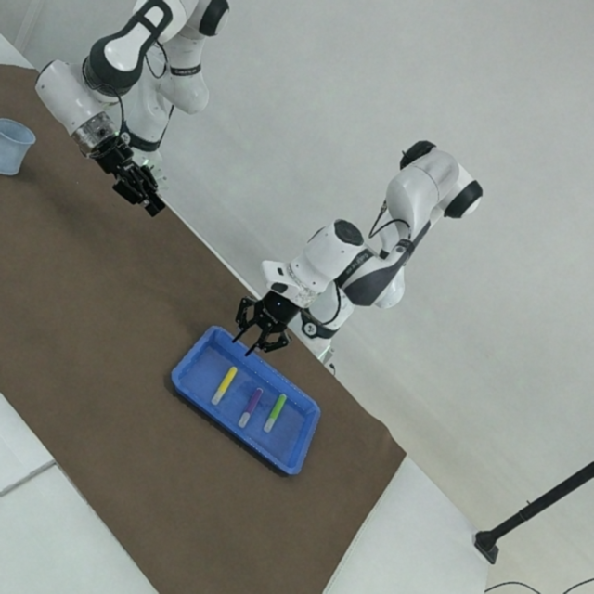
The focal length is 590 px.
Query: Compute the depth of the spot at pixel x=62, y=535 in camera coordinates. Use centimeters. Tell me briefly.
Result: Approximately 86.2 centimeters.
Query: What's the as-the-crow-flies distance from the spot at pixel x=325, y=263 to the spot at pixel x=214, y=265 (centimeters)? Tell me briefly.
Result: Just about 59.9 centimeters.
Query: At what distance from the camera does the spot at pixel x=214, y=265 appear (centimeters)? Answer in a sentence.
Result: That's 163.7 centimeters.
